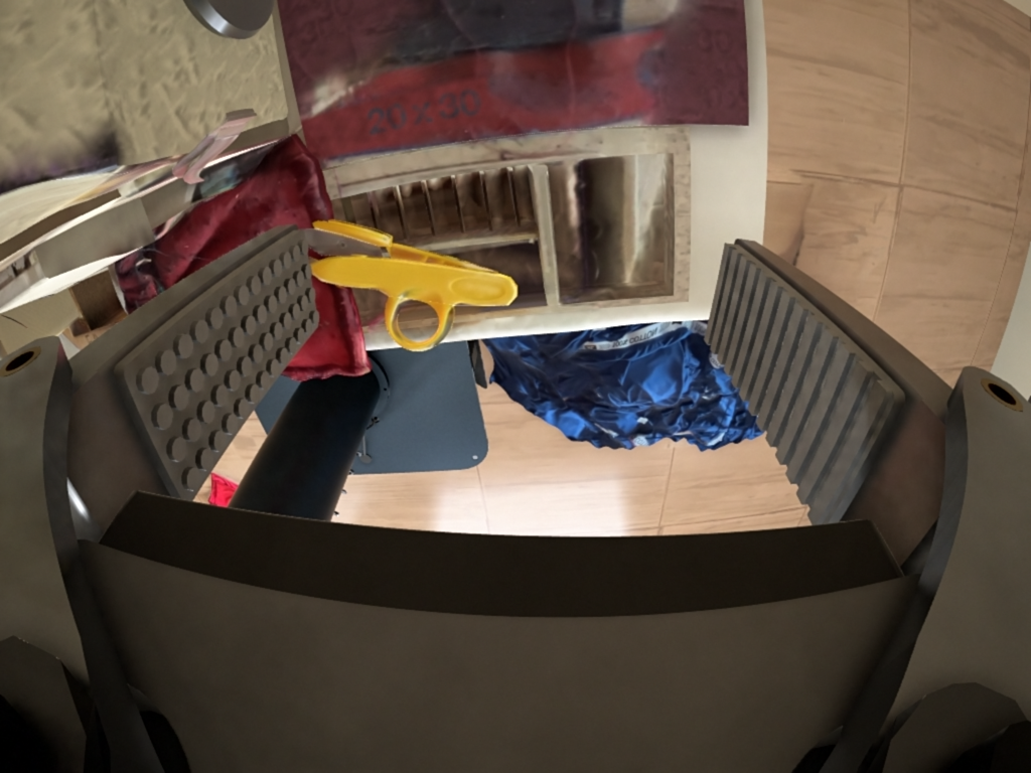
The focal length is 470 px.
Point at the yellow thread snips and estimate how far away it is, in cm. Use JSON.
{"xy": [446, 279], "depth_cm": 22.5}
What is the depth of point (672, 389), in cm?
104.4
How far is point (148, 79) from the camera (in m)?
0.090
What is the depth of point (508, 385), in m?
1.200
